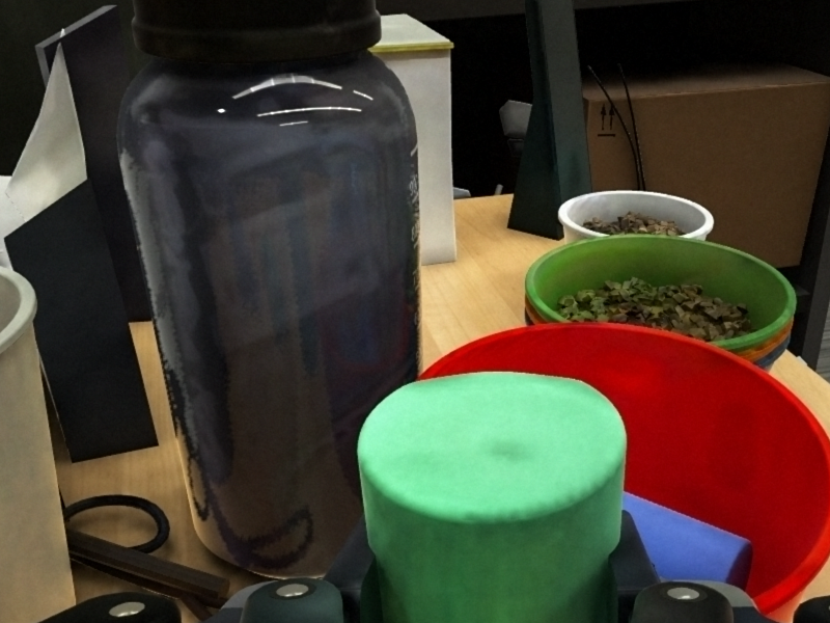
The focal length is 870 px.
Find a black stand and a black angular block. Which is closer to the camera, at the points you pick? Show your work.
Black stand: at (538, 198), depth ≈ 61.2 cm
Black angular block: at (85, 390), depth ≈ 37.5 cm
Compare the depths: 37.5 < 61.2
Answer: black angular block
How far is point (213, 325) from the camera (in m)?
0.262
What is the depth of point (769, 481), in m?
0.302
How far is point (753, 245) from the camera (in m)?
1.157
